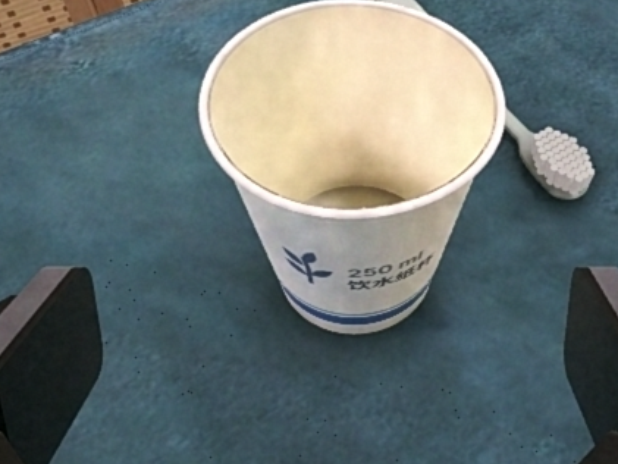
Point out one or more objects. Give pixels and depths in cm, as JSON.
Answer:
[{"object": "white toothbrush", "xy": [567, 168], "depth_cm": 26.7}, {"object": "white paper cup", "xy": [408, 115], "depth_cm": 23.9}]

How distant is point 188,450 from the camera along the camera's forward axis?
237mm

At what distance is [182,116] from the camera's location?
30.9 centimetres

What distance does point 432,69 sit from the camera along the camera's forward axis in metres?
0.220

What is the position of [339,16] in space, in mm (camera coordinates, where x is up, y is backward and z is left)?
(60, -218, -9)

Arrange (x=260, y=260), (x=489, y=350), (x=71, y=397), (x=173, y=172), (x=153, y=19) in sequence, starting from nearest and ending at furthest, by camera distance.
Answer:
1. (x=71, y=397)
2. (x=489, y=350)
3. (x=260, y=260)
4. (x=173, y=172)
5. (x=153, y=19)

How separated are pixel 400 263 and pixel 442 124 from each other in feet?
0.156

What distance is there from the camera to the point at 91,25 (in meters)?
0.339

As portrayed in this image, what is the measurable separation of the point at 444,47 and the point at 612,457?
0.154 meters

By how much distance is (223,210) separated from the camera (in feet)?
0.930

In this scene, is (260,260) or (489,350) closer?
(489,350)

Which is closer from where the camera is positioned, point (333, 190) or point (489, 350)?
point (489, 350)

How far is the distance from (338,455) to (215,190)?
0.108 metres

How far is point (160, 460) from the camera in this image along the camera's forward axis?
236 millimetres

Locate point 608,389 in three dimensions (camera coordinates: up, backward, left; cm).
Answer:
(-2.4, -11.4, -4.5)

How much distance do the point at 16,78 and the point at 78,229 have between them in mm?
82

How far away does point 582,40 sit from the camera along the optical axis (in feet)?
1.047

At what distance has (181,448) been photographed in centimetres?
23.8
